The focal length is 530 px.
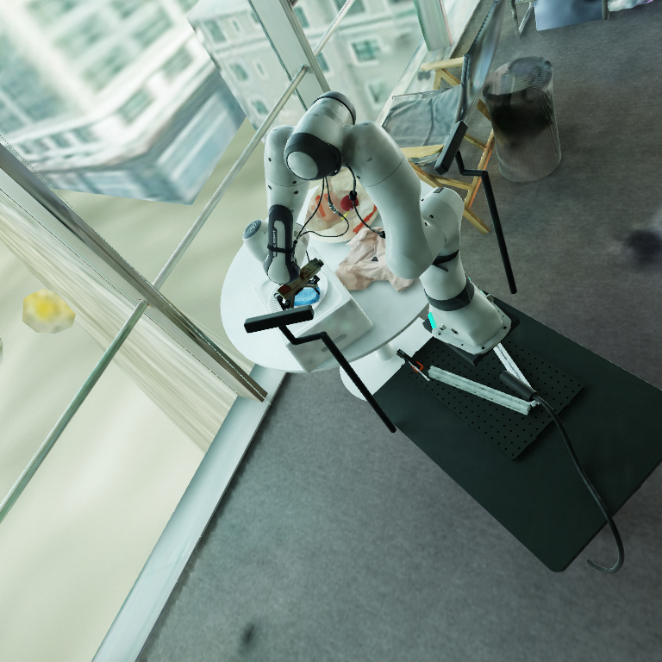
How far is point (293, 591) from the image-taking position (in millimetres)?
2187

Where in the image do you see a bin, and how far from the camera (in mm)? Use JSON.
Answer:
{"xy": [522, 78], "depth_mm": 2589}

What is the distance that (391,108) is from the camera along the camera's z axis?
3.137 m

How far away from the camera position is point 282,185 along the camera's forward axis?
48.41 inches

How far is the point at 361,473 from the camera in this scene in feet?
7.738

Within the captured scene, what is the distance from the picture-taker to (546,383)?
156.3 cm

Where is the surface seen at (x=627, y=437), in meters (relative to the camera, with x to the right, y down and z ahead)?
(0.783, 0.281, 1.397)

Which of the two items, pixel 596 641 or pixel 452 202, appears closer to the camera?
pixel 452 202

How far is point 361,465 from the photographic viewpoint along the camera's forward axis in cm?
238.2

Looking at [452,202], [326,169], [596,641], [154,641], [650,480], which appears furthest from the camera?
[154,641]

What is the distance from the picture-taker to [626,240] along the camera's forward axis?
246.6cm

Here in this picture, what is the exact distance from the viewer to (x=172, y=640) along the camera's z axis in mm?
2287

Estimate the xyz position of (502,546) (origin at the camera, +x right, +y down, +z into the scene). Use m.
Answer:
(0.636, 0.795, 1.959)

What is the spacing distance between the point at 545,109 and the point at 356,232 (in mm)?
1306

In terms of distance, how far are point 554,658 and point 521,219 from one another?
78.61 inches

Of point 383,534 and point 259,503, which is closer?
point 383,534

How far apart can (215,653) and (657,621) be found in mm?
1635

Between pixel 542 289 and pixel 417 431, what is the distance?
1231 mm
